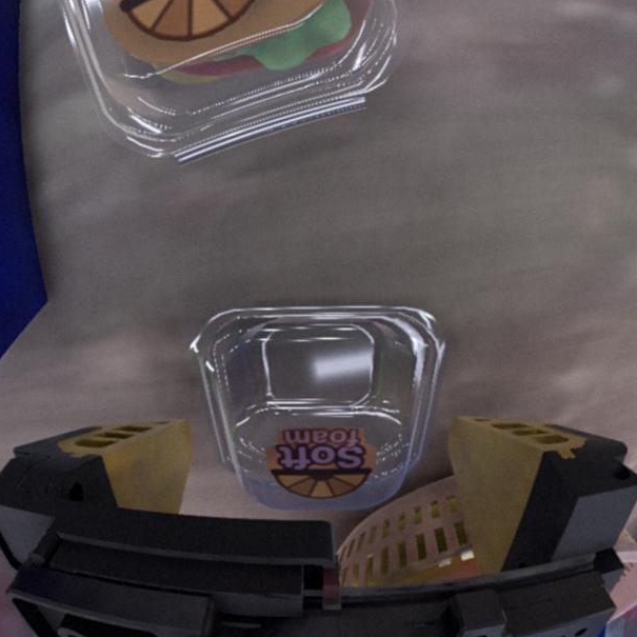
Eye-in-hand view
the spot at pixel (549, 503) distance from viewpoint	7.8 cm.
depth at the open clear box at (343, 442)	11.2 cm.
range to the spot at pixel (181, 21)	6.1 cm.
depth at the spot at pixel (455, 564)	13.3 cm.
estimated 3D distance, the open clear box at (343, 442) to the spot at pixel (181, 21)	10.7 cm.
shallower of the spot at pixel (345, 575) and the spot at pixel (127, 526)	The spot at pixel (127, 526).
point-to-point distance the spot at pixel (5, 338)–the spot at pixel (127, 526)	9.5 cm.
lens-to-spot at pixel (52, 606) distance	4.1 cm.
